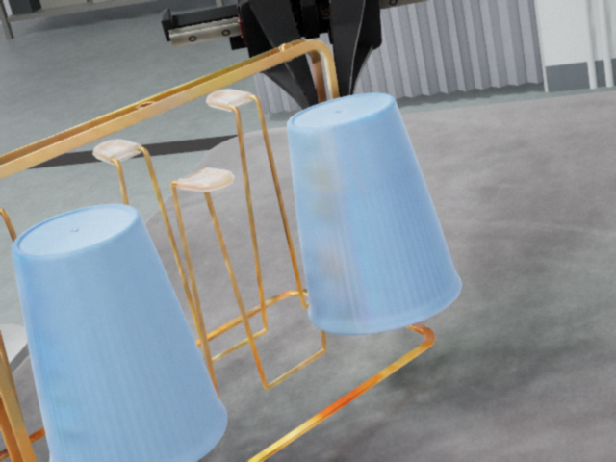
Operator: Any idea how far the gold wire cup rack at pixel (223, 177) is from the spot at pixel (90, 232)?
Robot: about 2.8 inches
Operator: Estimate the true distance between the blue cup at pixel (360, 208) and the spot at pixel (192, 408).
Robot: about 5.2 inches
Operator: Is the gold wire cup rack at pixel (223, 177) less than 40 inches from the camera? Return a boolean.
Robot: true
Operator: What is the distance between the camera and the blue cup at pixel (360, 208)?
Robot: about 21.8 inches
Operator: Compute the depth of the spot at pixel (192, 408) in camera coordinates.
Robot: about 19.5 inches
